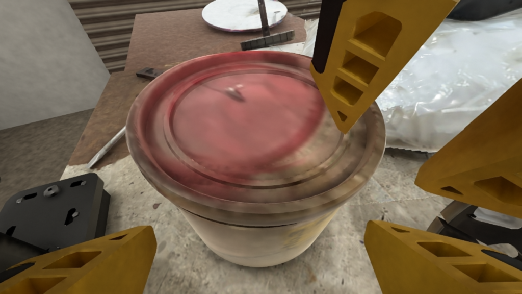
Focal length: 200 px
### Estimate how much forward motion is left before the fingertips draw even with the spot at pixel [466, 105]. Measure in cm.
About 12.3 centimetres.

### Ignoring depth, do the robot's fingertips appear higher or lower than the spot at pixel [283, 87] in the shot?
Lower.

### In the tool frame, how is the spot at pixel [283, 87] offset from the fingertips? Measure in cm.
1.9 centimetres to the right, 5.2 centimetres up and 9.1 centimetres forward.

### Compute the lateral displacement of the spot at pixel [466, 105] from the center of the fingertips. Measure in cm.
20.5 centimetres to the right.

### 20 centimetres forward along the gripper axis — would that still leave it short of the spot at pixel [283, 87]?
No.

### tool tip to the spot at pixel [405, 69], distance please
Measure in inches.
About 9.7 inches.

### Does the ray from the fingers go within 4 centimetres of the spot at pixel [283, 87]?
No.

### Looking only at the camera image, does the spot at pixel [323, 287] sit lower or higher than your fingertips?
Lower.

